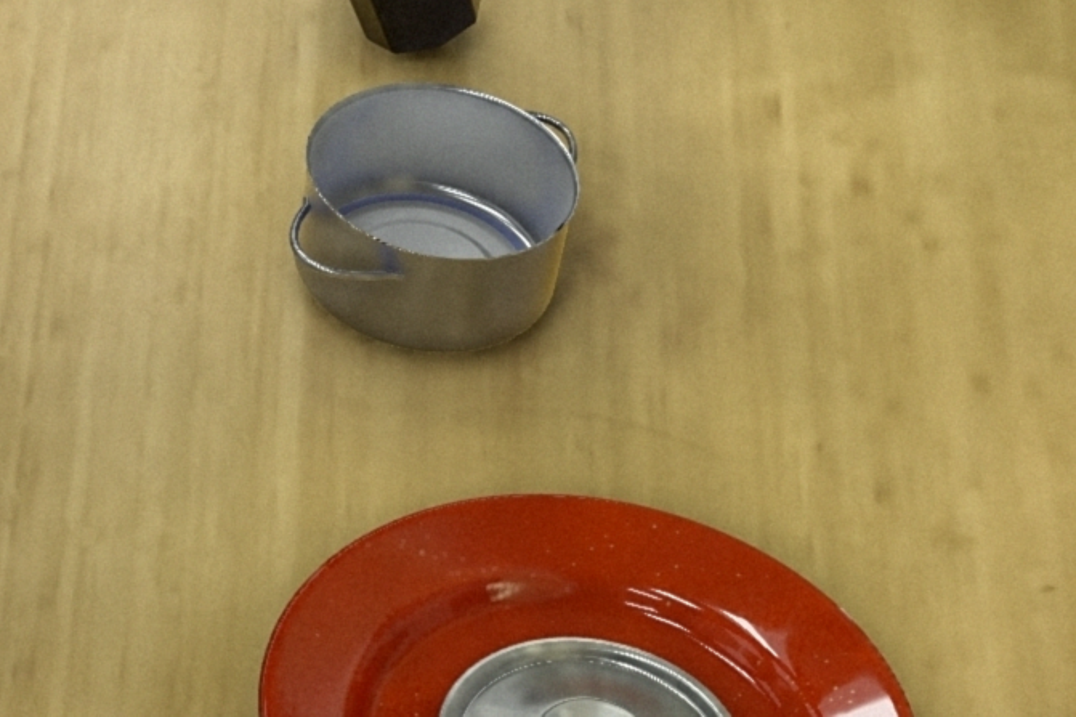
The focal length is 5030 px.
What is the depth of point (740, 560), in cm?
200.5
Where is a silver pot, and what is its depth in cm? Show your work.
Location: (430, 234)
Edge pixels: (301, 191), (564, 243)
Span in the image = √((564 - 301)² + (243 - 191)²) = 268 px
True span ≈ 11.2 cm
Depth = focal length × true span / span in the image = 5030 × 11.2 / 268 = 210.2 cm
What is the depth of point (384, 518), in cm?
201.9
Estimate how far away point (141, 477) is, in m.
2.010
